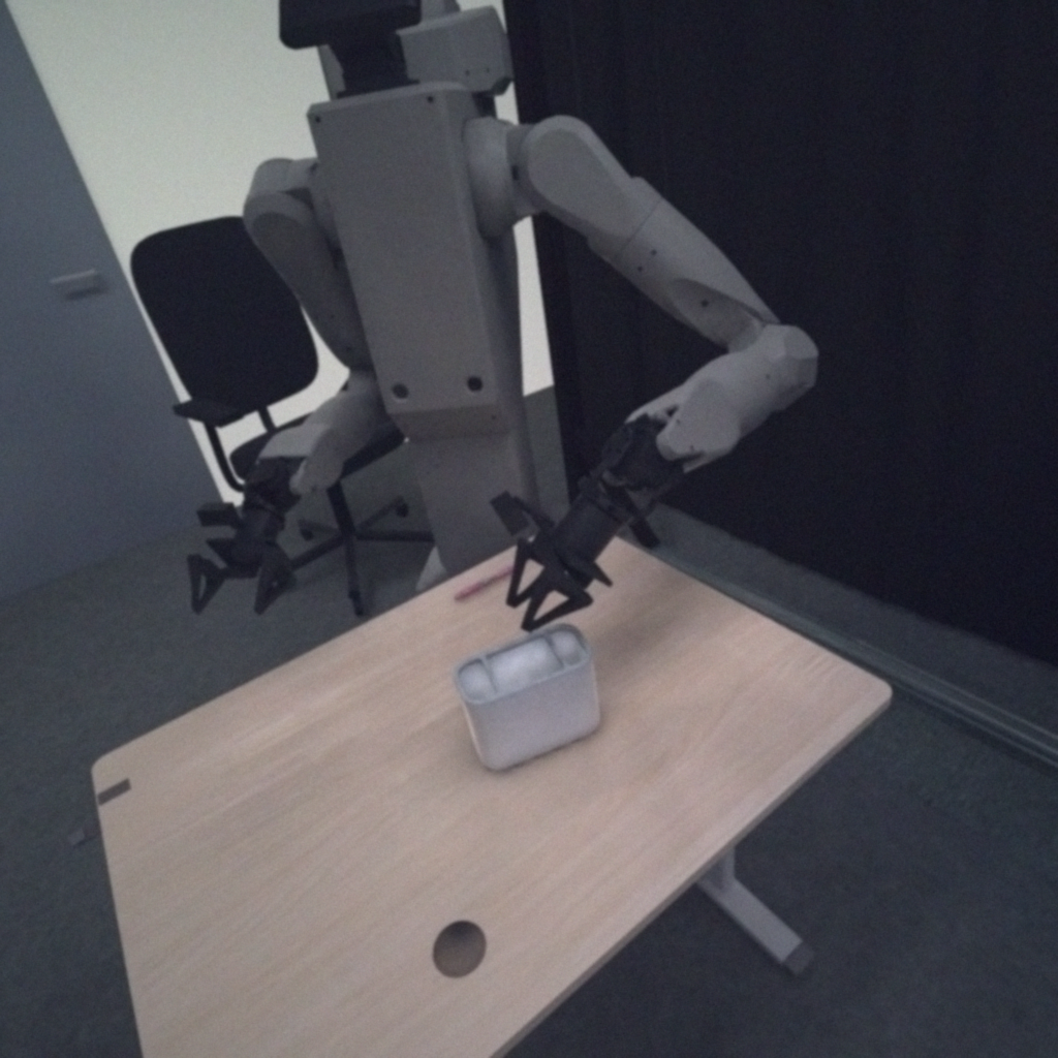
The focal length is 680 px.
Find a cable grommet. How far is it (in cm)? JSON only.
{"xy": [463, 942], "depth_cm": 61.2}
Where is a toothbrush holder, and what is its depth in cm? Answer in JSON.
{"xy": [517, 705], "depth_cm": 72.4}
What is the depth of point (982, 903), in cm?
116.5
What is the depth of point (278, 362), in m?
2.223
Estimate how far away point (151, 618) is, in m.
2.291
